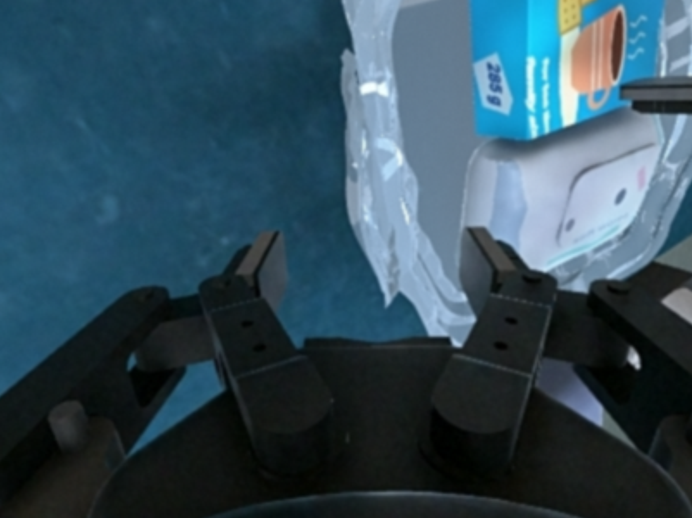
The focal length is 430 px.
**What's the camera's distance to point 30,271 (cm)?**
22.0 centimetres

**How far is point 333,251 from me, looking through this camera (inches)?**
11.9 inches

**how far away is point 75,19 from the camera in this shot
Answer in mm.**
198 millimetres

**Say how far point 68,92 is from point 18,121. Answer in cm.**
2.6 centimetres

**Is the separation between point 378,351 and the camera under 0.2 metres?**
yes

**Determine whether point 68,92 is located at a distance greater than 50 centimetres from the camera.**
no

